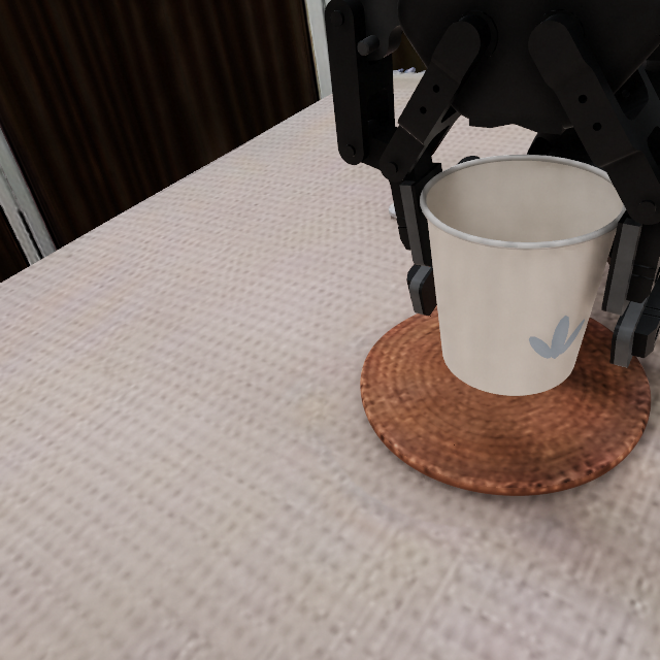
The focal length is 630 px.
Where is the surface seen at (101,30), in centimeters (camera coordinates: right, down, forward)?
(-33.1, -43.4, 91.5)

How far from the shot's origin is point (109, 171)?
3.420ft

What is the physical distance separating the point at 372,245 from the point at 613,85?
0.33 meters

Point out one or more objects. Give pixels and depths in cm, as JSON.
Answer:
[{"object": "white paper cup", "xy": [543, 221], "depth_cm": 26.5}]

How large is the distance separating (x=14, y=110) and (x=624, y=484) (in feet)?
3.34

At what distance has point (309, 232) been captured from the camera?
53.7 centimetres

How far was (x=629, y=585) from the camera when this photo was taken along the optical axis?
0.26 m

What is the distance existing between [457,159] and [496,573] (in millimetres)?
441

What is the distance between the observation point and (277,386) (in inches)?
15.20

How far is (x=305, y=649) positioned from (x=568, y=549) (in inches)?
4.73

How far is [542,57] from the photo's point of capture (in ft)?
0.58

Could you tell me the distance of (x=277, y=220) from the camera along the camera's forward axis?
56.3cm

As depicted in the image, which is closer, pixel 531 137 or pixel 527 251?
pixel 527 251

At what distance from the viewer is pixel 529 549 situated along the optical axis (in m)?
0.28

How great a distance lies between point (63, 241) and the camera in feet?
3.68

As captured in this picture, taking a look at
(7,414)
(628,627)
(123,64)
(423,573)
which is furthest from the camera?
(123,64)

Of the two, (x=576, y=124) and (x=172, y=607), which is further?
(x=172, y=607)

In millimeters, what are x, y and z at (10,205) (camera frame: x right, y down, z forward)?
(-530, -207, 1050)
